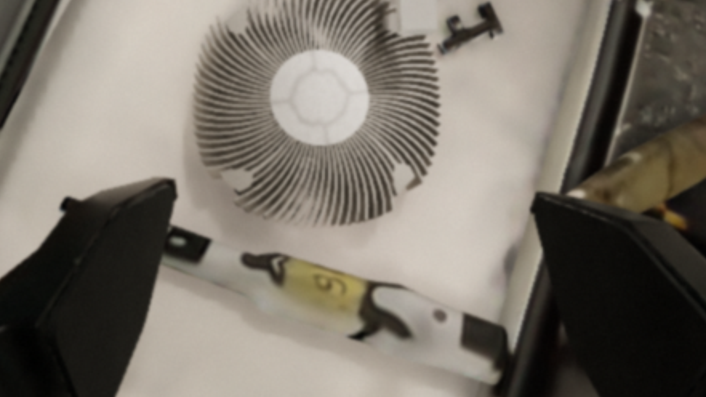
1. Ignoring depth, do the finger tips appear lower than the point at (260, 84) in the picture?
yes
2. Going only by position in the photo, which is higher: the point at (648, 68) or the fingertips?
the point at (648, 68)
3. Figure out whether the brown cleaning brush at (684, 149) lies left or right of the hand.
right
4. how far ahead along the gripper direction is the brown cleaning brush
5.4 centimeters
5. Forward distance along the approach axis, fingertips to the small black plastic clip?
9.9 centimeters
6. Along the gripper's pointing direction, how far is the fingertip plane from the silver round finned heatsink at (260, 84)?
6.0 centimeters
